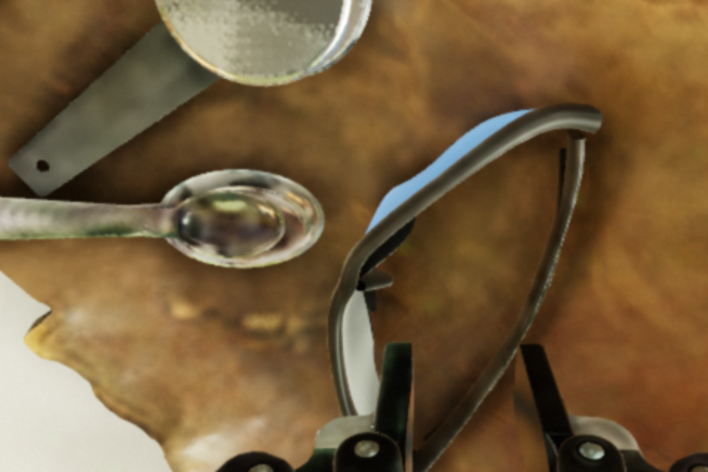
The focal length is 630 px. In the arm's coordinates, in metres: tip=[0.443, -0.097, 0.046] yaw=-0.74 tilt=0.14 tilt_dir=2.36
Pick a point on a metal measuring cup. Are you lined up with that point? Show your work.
Metal measuring cup: pixel (285, 6)
Spot straight below the gripper: (477, 287)
Error right in the picture ≈ -0.045 m
Error up in the picture ≈ 0.089 m
Picture right, in the arm's axes = (cos(yaw), sin(yaw)) = (cos(-0.74), sin(-0.74)) = (0.738, -0.674)
Picture up, in the arm's axes = (-sin(yaw), cos(yaw)) = (0.674, 0.738)
Move = error right × picture right + error up × picture up = -0.045 × (0.738, -0.674) + 0.089 × (0.674, 0.738) = (0.027, 0.096) m
Goal = tip + move = (0.443, -0.097) + (0.027, 0.096) = (0.470, -0.001) m
Distance to move = √(0.027² + 0.096²) = 0.100 m
Lined up (within 0.02 m)? 0.100 ≥ 0.02, so no
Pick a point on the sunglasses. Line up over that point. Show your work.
Sunglasses: pixel (349, 296)
Spot straight below the gripper: (477, 287)
Error right in the picture ≈ -0.033 m
Error up in the picture ≈ 0.013 m
Picture right, in the arm's axes = (cos(yaw), sin(yaw)) = (cos(-0.74), sin(-0.74)) = (0.738, -0.674)
Picture up, in the arm's axes = (-sin(yaw), cos(yaw)) = (0.674, 0.738)
Move = error right × picture right + error up × picture up = -0.033 × (0.738, -0.674) + 0.013 × (0.674, 0.738) = (-0.016, 0.032) m
Goal = tip + move = (0.443, -0.097) + (-0.016, 0.032) = (0.427, -0.065) m
Distance to move = √((-0.016)² + 0.032²) = 0.036 m
Lined up before moving (within 0.02 m)? 0.036 ≥ 0.02, so no
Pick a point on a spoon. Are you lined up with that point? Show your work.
Spoon: pixel (254, 208)
Spot straight below the gripper: (477, 287)
Error right in the picture ≈ -0.072 m
Error up in the picture ≈ 0.027 m
Picture right, in the arm's axes = (cos(yaw), sin(yaw)) = (cos(-0.74), sin(-0.74)) = (0.738, -0.674)
Picture up, in the arm's axes = (-sin(yaw), cos(yaw)) = (0.674, 0.738)
Move = error right × picture right + error up × picture up = -0.072 × (0.738, -0.674) + 0.027 × (0.674, 0.738) = (-0.035, 0.068) m
Goal = tip + move = (0.443, -0.097) + (-0.035, 0.068) = (0.408, -0.029) m
Distance to move = √((-0.035)² + 0.068²) = 0.076 m
Lined up (within 0.02 m)? 0.076 ≥ 0.02, so no
